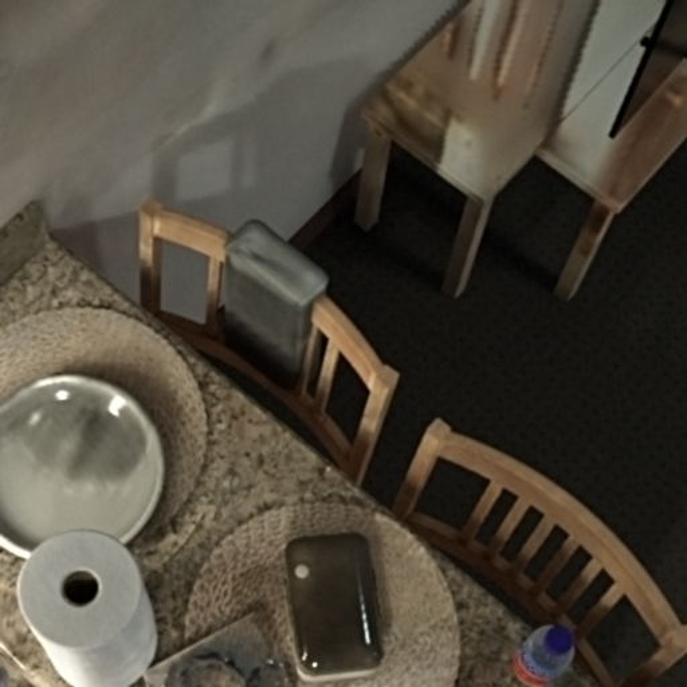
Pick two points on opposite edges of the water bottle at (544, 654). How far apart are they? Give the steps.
Physical size ≈ 5.9 cm
Edges: (528, 638), (562, 672)
Apparent size = √((562 - 528)² + (672 - 638)²) = 48 px
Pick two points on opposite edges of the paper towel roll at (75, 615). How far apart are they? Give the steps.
Physical size ≈ 13.6 cm
Edges: (32, 630), (145, 592)
Apparent size = √((145 - 32)² + (630 - 592)²) = 119 px
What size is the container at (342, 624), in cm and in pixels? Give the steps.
Physical size ≈ 19.3 cm
Edges: (325, 534), (341, 678)
Apparent size = √((341 - 325)² + (678 - 534)²) = 145 px
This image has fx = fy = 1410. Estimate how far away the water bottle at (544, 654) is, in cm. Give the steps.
Depth = focal length × physical size / apparent size = 1410 × 5.9 / 48 = 173.3 cm
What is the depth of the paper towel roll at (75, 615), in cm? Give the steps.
Depth = focal length × physical size / apparent size = 1410 × 13.6 / 119 = 161.1 cm
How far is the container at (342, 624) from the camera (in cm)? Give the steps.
Depth = focal length × physical size / apparent size = 1410 × 19.3 / 145 = 187.7 cm
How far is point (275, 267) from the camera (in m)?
2.004
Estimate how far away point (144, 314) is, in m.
2.110
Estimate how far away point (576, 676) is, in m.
1.928
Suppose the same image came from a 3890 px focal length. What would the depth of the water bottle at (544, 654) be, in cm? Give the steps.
Depth = focal length × physical size / apparent size = 3890 × 5.9 / 48 = 478.1 cm
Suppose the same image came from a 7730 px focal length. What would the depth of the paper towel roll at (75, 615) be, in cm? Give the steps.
Depth = focal length × physical size / apparent size = 7730 × 13.6 / 119 = 883.4 cm
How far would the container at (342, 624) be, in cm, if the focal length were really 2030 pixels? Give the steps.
Depth = focal length × physical size / apparent size = 2030 × 19.3 / 145 = 270.2 cm
